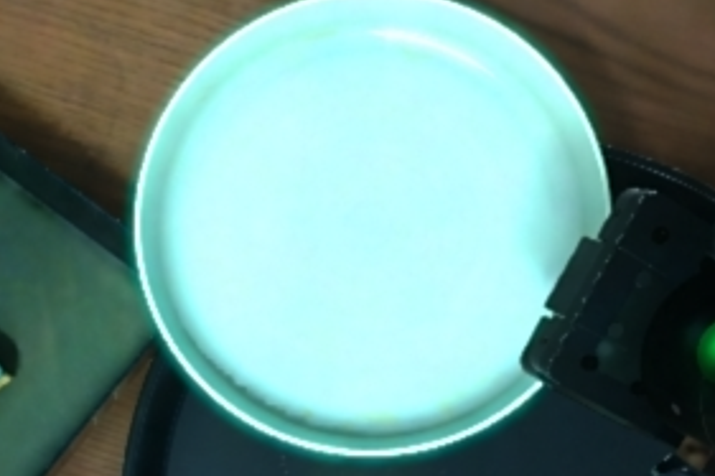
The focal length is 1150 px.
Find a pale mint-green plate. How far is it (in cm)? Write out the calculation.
Location: (464, 171)
Edges: (276, 434), (450, 2)
Size in pixels = sqrt((450 - 276)**2 + (434 - 2)**2) = 466 px
Physical size ~ 18.6 cm
Distance = focal length * physical size / size in pixels = 1150 * 18.6 / 466 = 45.9 cm
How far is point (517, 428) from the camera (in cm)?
54.5
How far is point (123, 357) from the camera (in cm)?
55.2
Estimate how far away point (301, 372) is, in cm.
46.1
